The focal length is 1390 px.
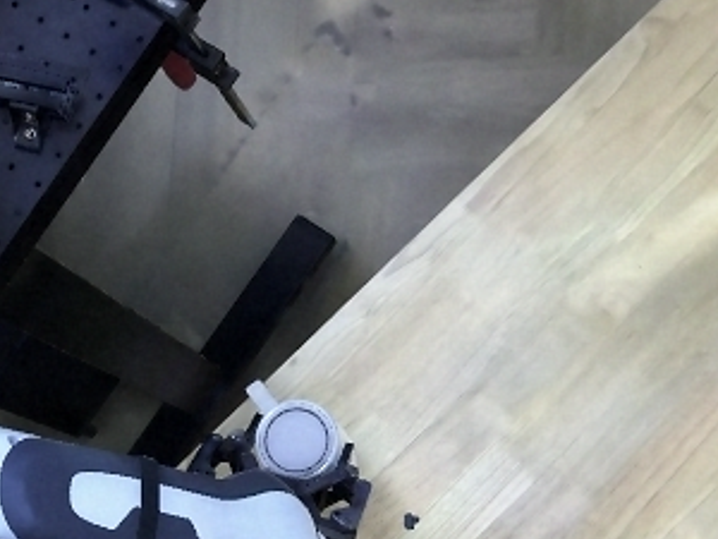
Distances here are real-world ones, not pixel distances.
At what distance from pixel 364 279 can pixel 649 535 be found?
0.877 meters

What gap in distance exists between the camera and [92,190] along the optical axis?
83.87 inches

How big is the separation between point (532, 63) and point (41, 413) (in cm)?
86.9

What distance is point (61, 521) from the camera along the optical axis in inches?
27.80

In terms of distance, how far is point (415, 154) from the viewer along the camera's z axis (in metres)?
2.057

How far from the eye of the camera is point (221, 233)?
2.076 m

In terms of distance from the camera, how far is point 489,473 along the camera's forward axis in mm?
1241

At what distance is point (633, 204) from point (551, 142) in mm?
96

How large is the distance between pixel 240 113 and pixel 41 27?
22.9cm

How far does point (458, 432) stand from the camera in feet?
4.118

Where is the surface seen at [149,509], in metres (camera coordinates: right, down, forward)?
(-0.115, 0.132, 0.754)

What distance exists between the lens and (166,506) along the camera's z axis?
76.9 cm

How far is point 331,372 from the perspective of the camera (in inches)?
50.77

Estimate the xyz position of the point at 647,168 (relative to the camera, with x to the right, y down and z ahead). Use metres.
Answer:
(0.262, -0.091, 1.291)

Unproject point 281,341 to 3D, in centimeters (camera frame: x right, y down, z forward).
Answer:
(-11.3, 10.5, 201.6)

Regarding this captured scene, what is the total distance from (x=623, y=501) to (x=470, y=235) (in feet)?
0.915

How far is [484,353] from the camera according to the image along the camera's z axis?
1270 millimetres
